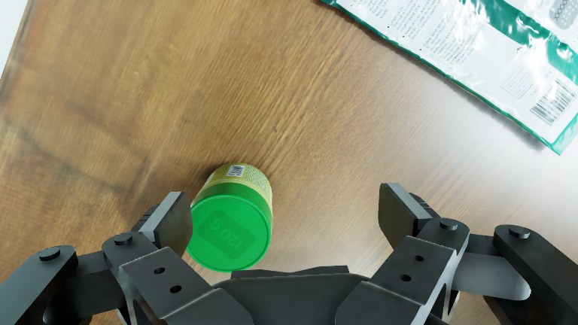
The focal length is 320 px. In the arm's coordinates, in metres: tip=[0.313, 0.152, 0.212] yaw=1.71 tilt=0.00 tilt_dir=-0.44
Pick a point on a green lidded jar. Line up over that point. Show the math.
Green lidded jar: pixel (239, 171)
Where the gripper would land: (281, 130)
Offset right in the image ~ -0.037 m
Offset up in the image ~ -0.029 m
Image right, in the arm's axes = (cos(yaw), sin(yaw)) = (cos(1.71), sin(1.71)) = (-0.139, 0.990)
Image up, in the arm's axes = (-sin(yaw), cos(yaw)) = (-0.990, -0.139)
Move = offset right * image right + offset up * image up = -0.037 * (-0.139, 0.990) + (-0.029) * (-0.990, -0.139) = (0.034, -0.033) m
New position = tip + move = (0.313, 0.152) + (0.034, -0.033) = (0.347, 0.119) m
Distance to move = sqrt(0.034**2 + (-0.033)**2) = 0.047 m
Already lined up (within 0.02 m)? 0.047 >= 0.02, so no
